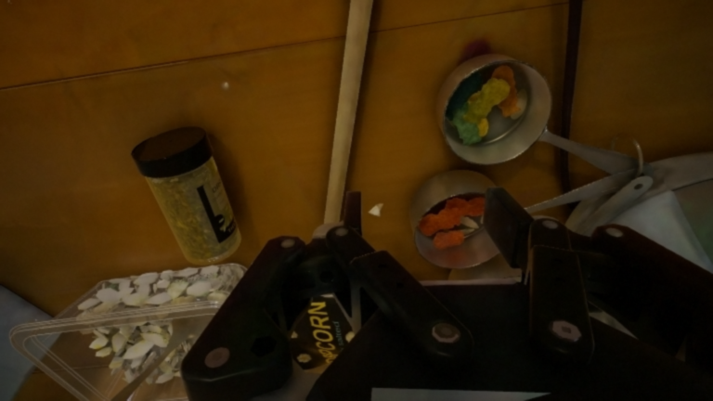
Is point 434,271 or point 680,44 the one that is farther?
point 434,271

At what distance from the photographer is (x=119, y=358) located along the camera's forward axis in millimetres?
325

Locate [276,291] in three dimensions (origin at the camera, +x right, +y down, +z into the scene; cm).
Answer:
(-2.3, 2.6, 10.0)

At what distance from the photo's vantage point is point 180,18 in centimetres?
19.8

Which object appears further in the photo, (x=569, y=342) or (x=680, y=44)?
(x=680, y=44)

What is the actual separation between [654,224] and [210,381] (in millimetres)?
253

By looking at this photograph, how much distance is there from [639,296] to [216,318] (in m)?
0.131

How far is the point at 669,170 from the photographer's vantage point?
0.754 feet

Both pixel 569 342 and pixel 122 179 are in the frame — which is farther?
pixel 122 179

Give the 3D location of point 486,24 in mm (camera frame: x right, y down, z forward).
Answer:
(75, -101, 202)

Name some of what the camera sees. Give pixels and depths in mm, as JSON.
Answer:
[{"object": "metal measuring cup", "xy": [503, 71], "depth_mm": 210}, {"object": "jar", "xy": [184, 200], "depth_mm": 218}, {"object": "wooden spoon", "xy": [353, 70], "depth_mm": 201}]

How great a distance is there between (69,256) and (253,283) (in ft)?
0.980

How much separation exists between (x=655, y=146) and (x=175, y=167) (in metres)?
0.321

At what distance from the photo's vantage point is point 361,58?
199 millimetres

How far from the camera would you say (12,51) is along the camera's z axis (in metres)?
0.207

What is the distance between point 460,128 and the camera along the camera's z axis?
22.4 cm

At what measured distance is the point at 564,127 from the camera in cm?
22.1

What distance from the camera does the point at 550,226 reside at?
122 mm
